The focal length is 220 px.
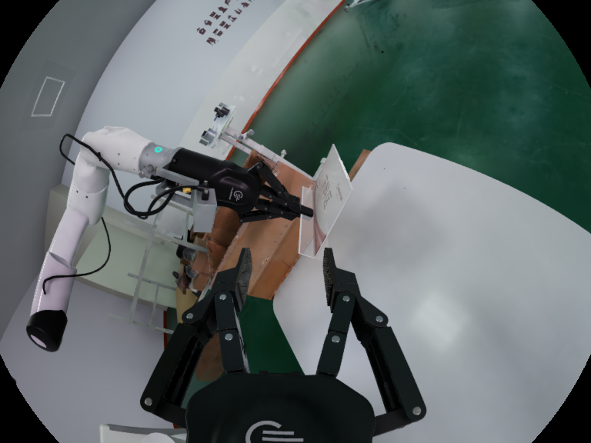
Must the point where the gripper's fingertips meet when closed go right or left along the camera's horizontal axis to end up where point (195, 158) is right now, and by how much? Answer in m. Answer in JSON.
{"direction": "left", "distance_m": 0.149}

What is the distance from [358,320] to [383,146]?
1.785 feet

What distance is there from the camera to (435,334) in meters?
0.294

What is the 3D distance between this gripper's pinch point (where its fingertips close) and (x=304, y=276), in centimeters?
45.5

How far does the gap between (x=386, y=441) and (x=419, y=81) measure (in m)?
2.122

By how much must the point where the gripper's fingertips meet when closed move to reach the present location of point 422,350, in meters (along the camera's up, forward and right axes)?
(-0.199, 0.133, 0.226)

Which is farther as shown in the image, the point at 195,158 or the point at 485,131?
the point at 485,131

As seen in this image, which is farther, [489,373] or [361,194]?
[361,194]

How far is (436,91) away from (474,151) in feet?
2.146

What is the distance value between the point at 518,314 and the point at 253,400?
0.384 metres

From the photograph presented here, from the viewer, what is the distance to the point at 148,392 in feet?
0.200

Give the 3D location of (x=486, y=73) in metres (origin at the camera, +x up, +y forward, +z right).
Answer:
(1.036, 0.896, 1.338)

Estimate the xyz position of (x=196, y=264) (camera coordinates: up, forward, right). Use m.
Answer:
(-0.367, 1.733, -0.834)

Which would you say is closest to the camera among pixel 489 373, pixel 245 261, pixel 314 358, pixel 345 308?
pixel 345 308

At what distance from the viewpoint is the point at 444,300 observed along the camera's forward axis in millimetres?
307

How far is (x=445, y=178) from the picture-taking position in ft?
1.245

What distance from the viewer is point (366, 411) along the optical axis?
0.060m

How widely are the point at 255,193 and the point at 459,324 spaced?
1.309 feet

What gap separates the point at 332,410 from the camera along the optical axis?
0.062m

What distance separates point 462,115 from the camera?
3.383 feet

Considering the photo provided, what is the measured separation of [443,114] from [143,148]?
5.334 feet

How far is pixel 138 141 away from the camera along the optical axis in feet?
0.974

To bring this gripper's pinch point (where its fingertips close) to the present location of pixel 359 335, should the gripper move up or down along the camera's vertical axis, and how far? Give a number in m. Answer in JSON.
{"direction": "down", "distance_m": 0.040}

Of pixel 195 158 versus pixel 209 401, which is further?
pixel 195 158

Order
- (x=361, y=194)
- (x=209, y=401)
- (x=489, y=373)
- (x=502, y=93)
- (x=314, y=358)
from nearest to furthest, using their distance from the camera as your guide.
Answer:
(x=209, y=401)
(x=489, y=373)
(x=314, y=358)
(x=361, y=194)
(x=502, y=93)

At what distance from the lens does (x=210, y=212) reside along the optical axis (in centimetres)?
26.2

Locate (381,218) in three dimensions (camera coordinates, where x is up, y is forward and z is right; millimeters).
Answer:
(8, 479, 194)
